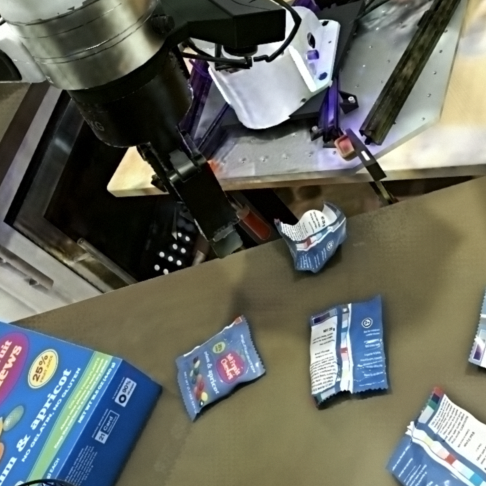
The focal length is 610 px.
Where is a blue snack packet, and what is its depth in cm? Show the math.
Location: (200, 378)
Endpoints: (181, 392), (253, 344)
Size in pixels = sqrt((253 - 181)^2 + (392 - 344)^2) = 87 px
Actual size: about 7.8 cm
Depth = focal length * actual size / size in pixels = 610 * 7.8 / 87 = 54.7 cm
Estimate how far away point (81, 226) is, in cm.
132.5
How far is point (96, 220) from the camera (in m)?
1.37
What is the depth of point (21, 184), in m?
1.25
